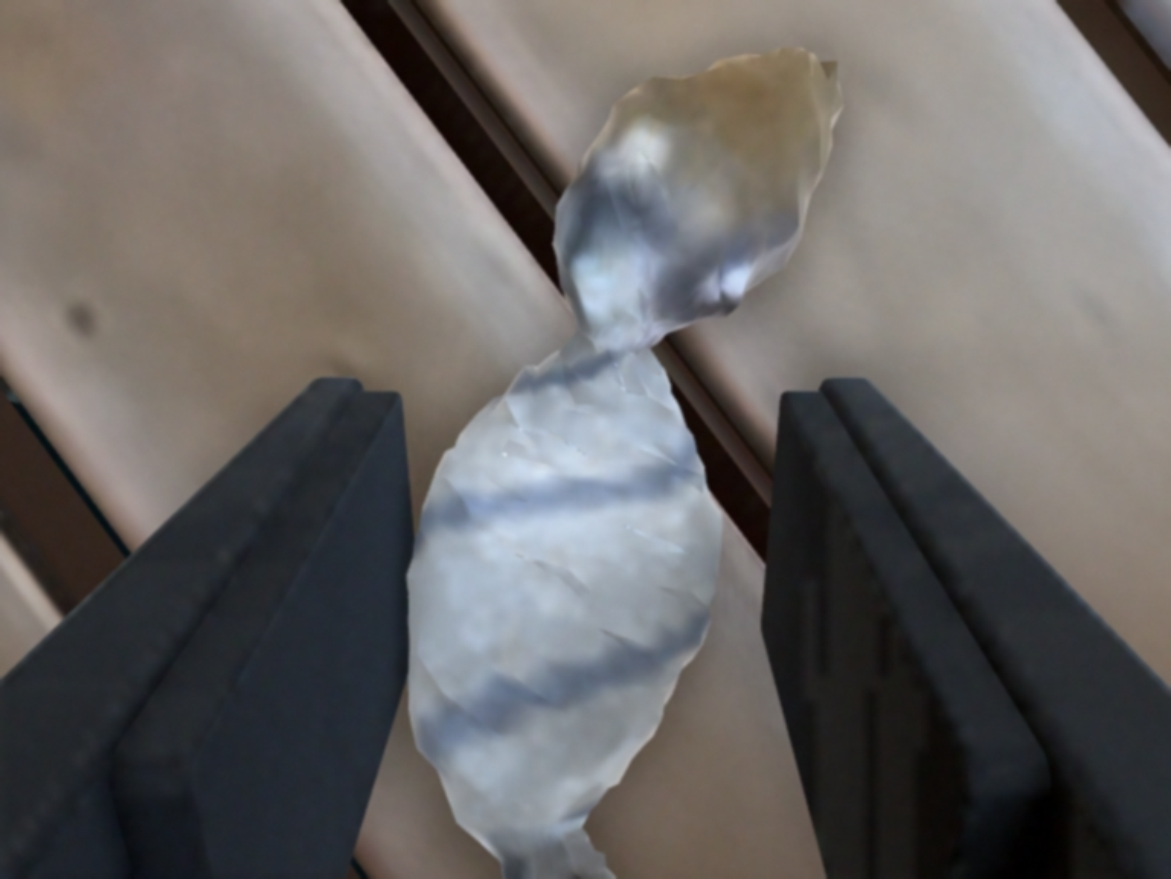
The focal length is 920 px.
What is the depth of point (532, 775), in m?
0.067
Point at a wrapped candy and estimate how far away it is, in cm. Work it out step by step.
Pixel: (542, 701)
Edge pixels: (492, 853), (692, 75)
Span in the image = √((692 − 492)² + (853 − 75)²) = 803 px
Physical span ≈ 6.0 cm
Depth = focal length × physical span / span in the image = 920 × 6.0 / 803 = 6.9 cm
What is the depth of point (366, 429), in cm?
6.4
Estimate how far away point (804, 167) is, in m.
0.071
